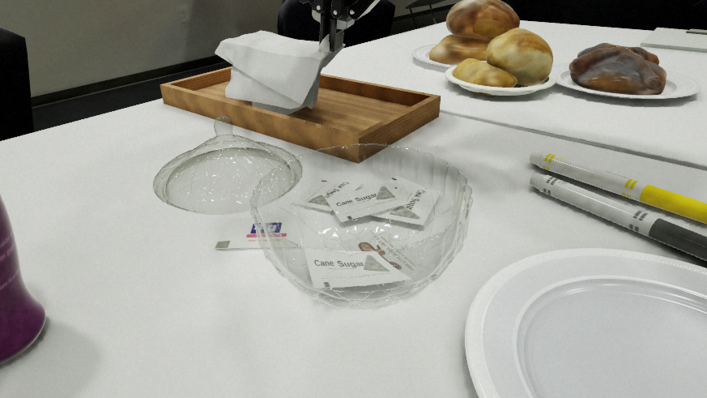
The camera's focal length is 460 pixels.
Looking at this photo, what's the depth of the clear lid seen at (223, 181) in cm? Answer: 34.9 cm from the camera.
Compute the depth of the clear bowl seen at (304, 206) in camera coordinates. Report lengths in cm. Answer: Around 31.1 cm.
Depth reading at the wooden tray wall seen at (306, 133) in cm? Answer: The camera is 45.3 cm from the wooden tray wall seen at (306, 133).
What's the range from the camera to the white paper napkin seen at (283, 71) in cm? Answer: It's 50.1 cm away.
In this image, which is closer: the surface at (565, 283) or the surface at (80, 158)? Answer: Going with the surface at (565, 283).
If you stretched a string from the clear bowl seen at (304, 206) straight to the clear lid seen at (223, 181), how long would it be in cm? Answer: About 7.8 cm apart.
